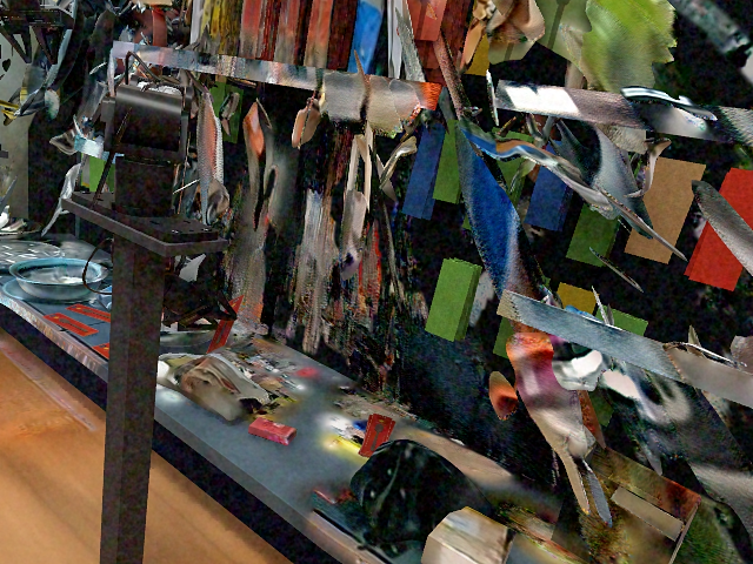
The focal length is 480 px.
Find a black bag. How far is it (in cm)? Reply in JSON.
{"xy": [395, 472], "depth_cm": 77.0}
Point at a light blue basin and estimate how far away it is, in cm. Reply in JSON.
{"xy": [61, 277], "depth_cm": 142.6}
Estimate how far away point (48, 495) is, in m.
0.92
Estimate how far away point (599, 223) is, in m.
0.79
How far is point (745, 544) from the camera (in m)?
0.80
